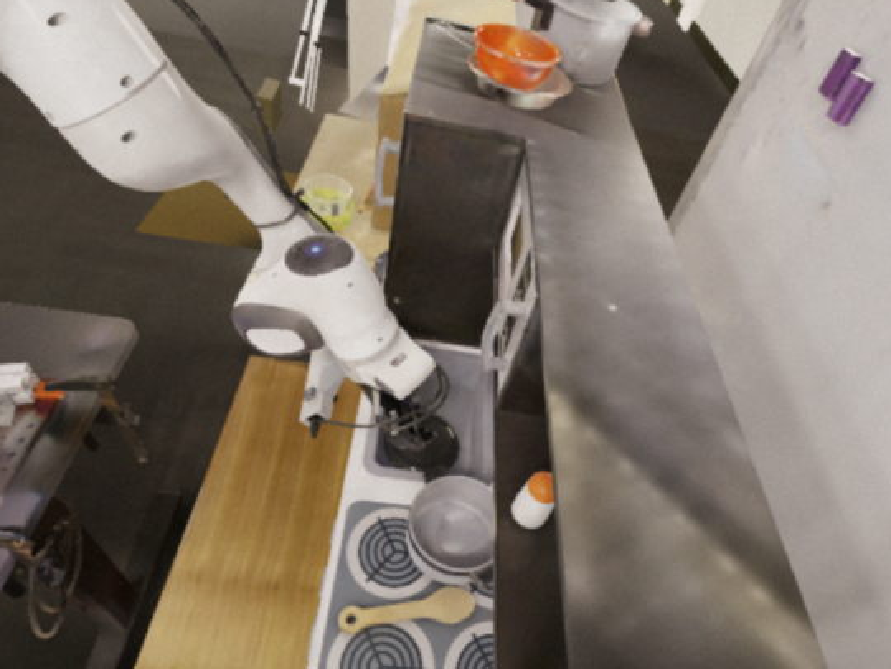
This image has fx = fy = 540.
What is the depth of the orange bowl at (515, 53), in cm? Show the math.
Physical span ~ 9.7 cm
Edges: (476, 44), (552, 69)
Span in the image = sqrt((552 - 476)**2 + (69 - 44)**2) = 80 px
Depth = focal length * physical span / span in the image = 540 * 9.7 / 80 = 65.5 cm
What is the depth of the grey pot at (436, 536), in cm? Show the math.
Physical span ~ 13.2 cm
Edges: (449, 474), (449, 584)
Span in the image = 584 - 474 = 110 px
Depth = focal length * physical span / span in the image = 540 * 13.2 / 110 = 64.8 cm
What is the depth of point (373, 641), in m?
0.612
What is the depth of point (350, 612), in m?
0.618
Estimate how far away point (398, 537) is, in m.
0.693
